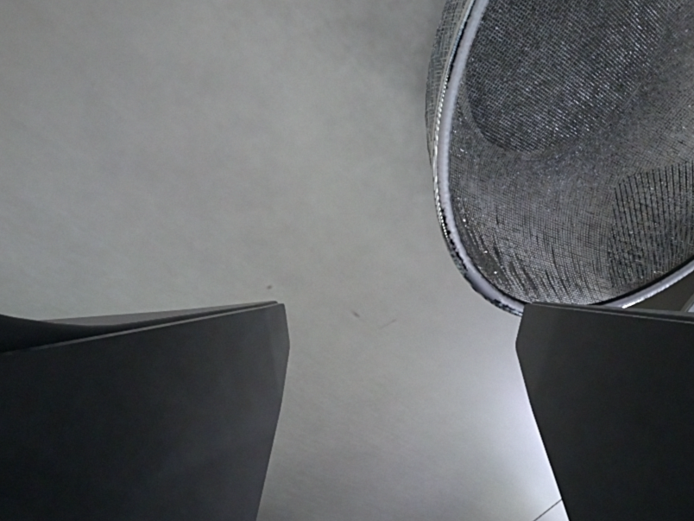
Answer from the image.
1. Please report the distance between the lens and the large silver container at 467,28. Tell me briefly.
Depth: 160 mm.
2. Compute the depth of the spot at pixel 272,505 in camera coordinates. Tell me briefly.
Maybe 406 mm.
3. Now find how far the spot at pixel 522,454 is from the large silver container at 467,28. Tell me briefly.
Straight line: 444 mm.
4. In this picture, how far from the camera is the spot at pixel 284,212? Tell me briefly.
About 269 mm.
